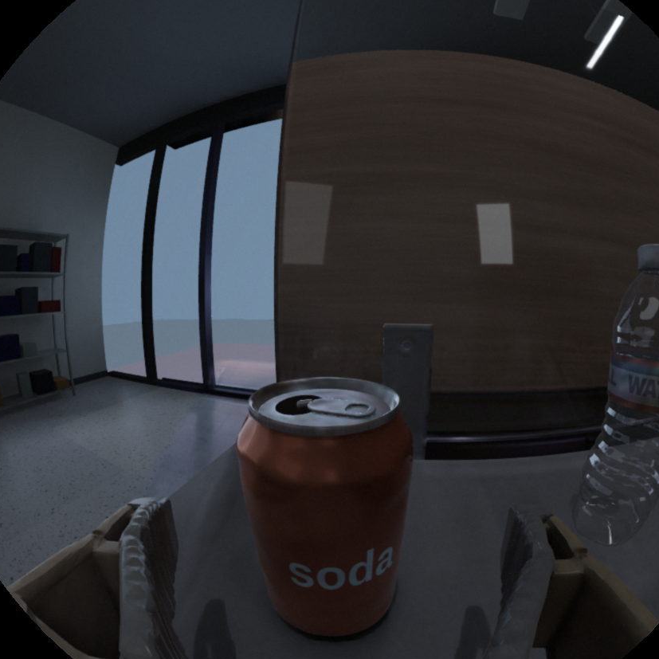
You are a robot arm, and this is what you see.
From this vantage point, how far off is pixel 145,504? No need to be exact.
about 7 centimeters
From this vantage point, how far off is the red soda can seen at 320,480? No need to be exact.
about 7 centimeters
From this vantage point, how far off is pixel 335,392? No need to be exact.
about 12 centimeters
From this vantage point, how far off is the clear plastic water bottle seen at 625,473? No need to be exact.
about 9 centimeters
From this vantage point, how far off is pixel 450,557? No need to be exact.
about 13 centimeters
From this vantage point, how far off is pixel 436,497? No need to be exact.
about 20 centimeters
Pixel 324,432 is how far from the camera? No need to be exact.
about 8 centimeters
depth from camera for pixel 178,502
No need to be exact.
about 19 centimeters
